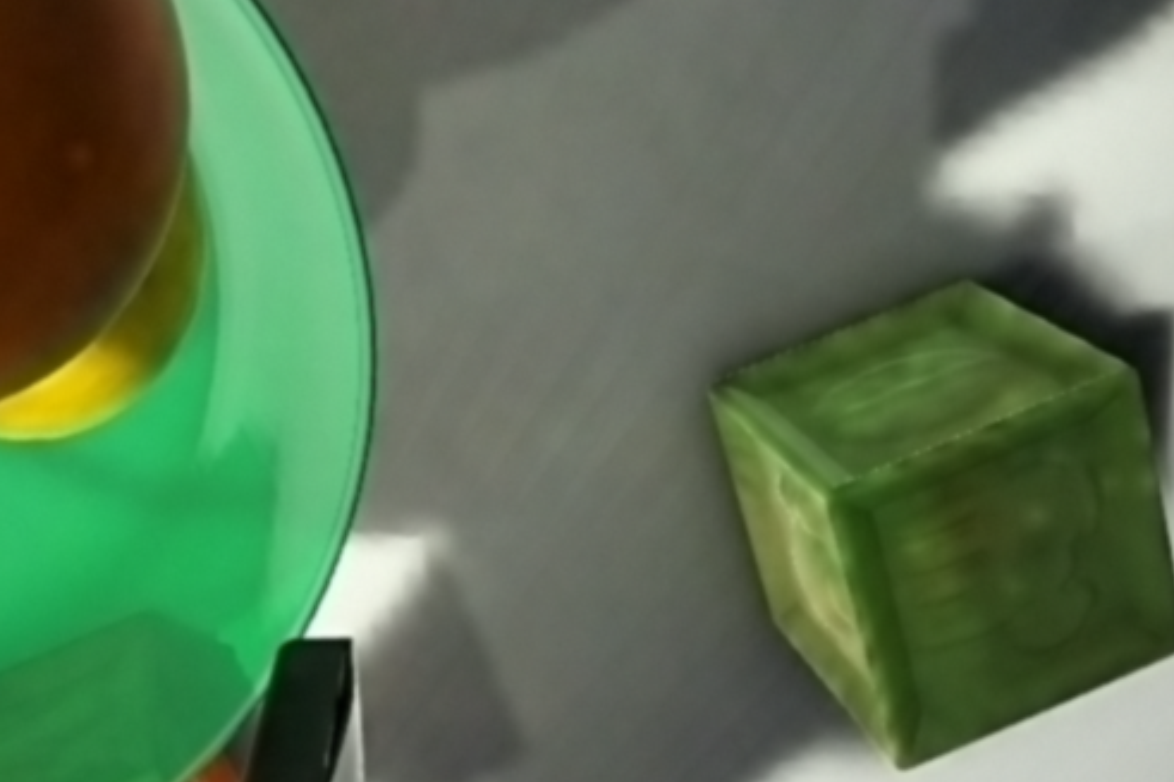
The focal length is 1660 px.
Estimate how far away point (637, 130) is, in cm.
28.6
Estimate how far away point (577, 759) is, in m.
0.322
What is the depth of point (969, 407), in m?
0.270
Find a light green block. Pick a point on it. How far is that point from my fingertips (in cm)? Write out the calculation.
Where the fingertips would meet: at (785, 658), depth ~ 16.9 cm
Light green block: at (933, 541), depth ~ 26.3 cm
Forward = object depth - fingertip depth = 26.3 - 16.9 = 9.4 cm
Right of the fingertips ~ 4.2 cm
Down from the fingertips ~ 0.1 cm
Straight-line distance = sqrt(forward**2 + right**2 + down**2) = sqrt(9.4**2 + 4.2**2 + 0.1**2) = 10.3 cm
